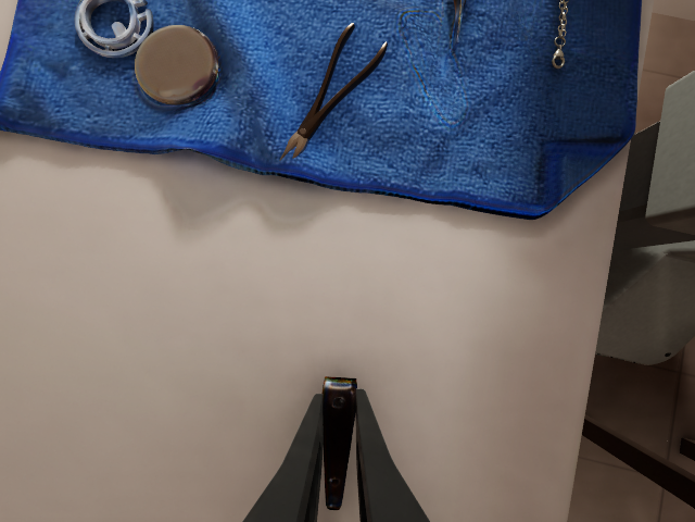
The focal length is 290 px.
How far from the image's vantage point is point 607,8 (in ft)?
0.48

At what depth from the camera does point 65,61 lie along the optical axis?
0.15m

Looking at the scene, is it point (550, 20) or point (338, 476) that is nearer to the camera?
point (338, 476)

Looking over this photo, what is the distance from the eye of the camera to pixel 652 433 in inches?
37.00

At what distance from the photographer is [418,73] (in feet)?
0.47

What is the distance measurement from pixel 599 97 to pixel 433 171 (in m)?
0.09

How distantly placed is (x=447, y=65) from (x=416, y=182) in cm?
6.2

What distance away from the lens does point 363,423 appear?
0.297 feet

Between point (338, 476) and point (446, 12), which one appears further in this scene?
point (446, 12)

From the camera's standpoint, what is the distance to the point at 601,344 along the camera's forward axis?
0.60 m

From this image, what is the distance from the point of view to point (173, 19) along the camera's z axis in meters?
0.15

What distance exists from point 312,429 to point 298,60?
16.4 cm

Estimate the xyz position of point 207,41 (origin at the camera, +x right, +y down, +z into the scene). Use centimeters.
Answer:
(-6.9, -10.8, 14.4)

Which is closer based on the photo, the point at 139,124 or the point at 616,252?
the point at 139,124

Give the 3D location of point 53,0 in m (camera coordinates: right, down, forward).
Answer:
(-0.153, -0.135, 0.152)

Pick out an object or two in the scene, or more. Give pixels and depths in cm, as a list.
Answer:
- small brown pliers (310,122): 13.8 cm
- silver charm bracelet chain (558,56): 14.3 cm
- nail clipper (337,463): 11.3 cm
- plastic movement ring (131,36): 14.6 cm

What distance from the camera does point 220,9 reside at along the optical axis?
14.8 cm

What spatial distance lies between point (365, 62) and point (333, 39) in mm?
20
